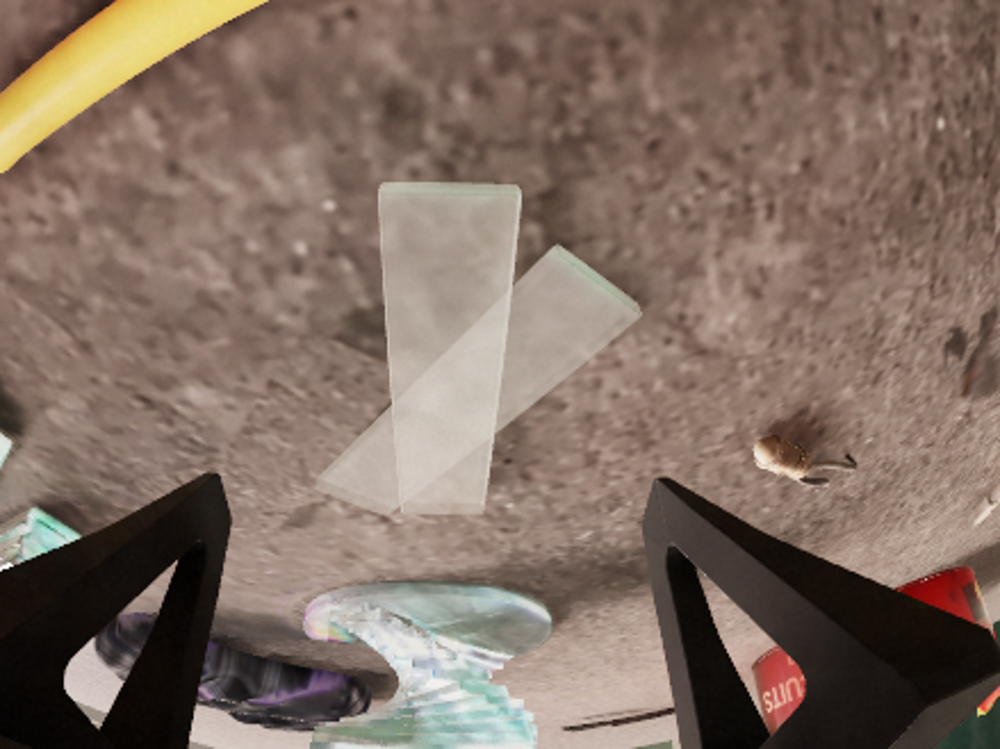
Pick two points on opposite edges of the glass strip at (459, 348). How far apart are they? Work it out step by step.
Actual span ~ 2.8 cm
Edge pixels: (387, 348), (505, 348)
Span in pixels = 505 - 387 = 118 px
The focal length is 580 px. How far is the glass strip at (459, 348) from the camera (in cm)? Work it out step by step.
Depth = focal length * actual span / span in pixels = 580 * 2.8 / 118 = 13.8 cm
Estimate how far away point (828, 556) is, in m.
0.263
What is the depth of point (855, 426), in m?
0.179
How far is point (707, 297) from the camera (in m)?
0.138
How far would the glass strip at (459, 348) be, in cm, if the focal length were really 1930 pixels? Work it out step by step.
Depth = focal length * actual span / span in pixels = 1930 * 2.8 / 118 = 45.8 cm
